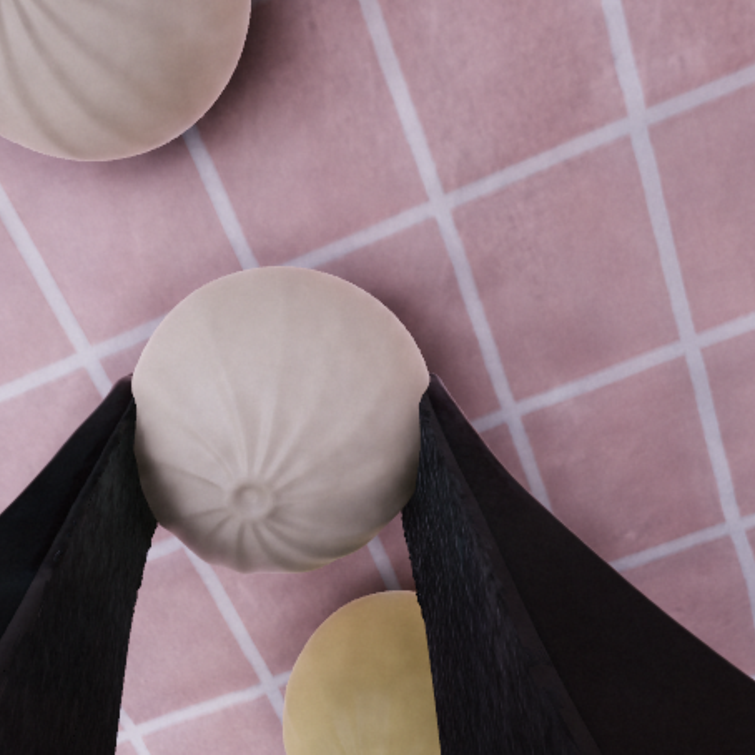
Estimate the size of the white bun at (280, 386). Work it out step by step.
Real size ~ 4.6 cm
Edge pixels: (280, 266), (280, 573)
Apparent size = 573 - 266 = 307 px
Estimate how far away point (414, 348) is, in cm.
9.4
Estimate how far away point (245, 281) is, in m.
0.089
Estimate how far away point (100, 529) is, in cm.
7.7
